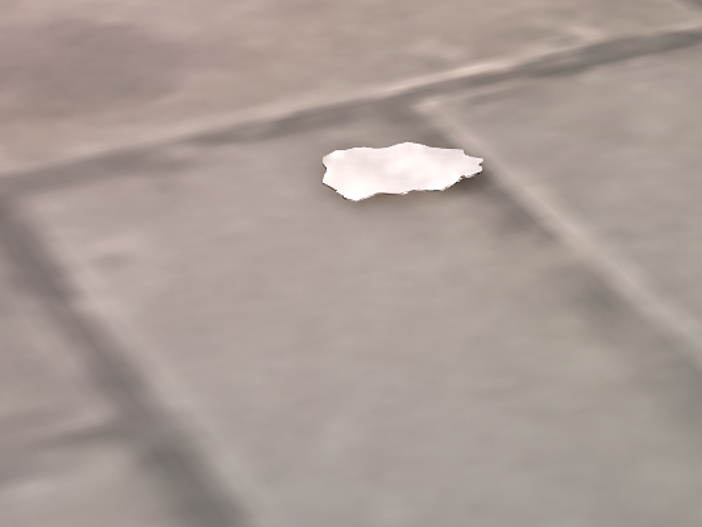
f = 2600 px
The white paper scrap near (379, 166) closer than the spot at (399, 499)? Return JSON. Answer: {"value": false}
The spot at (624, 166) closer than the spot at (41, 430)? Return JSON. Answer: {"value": false}
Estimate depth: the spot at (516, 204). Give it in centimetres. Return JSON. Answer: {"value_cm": 54.6}
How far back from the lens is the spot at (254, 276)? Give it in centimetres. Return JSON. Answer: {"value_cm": 52.1}
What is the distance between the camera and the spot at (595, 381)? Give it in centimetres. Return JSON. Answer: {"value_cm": 48.7}
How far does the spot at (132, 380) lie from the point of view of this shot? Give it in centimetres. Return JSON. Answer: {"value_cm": 48.7}
